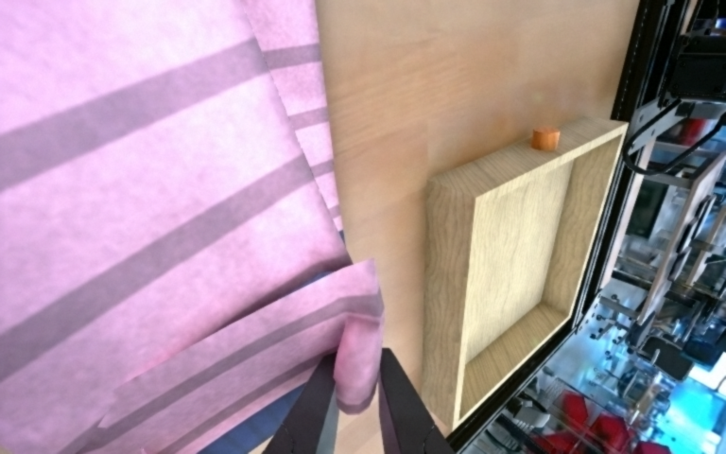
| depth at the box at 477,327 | 0.36 metres |
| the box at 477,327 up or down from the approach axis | Down |
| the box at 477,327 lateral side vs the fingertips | Right |
